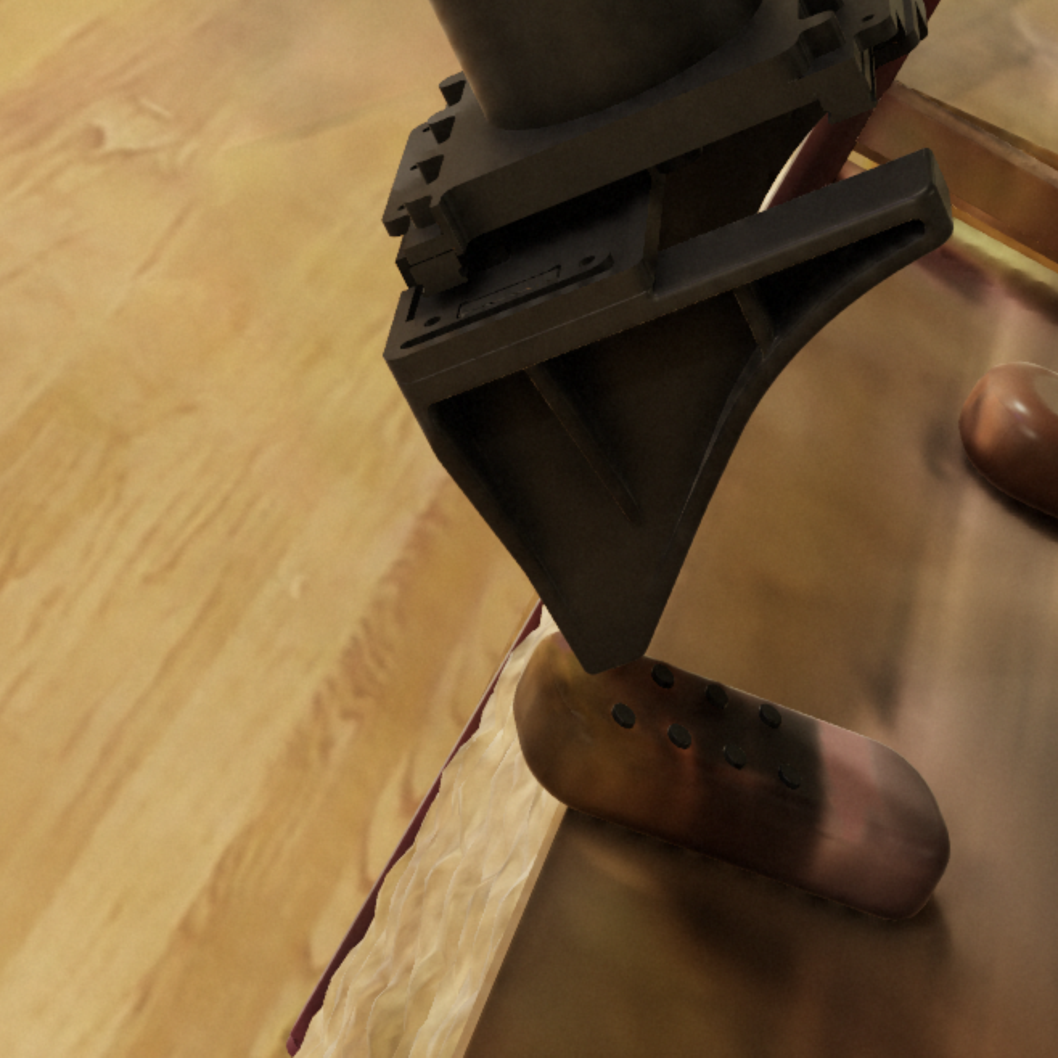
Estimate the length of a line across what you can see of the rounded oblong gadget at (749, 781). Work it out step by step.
Physical span ~ 9.8 cm
Opposite edges: (513, 697), (950, 853)
Apparent span = sqrt((950 - 513)**2 + (853 - 697)**2) = 464 px
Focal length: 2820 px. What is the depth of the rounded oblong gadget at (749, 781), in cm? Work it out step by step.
Distance = focal length * physical span / apparent span = 2820 * 9.8 / 464 = 59.6 cm
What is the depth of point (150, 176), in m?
1.801
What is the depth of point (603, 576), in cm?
53.2
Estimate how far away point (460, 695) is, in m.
1.465
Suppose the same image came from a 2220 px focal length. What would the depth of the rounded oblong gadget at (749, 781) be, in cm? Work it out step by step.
Distance = focal length * physical span / apparent span = 2220 * 9.8 / 464 = 46.9 cm
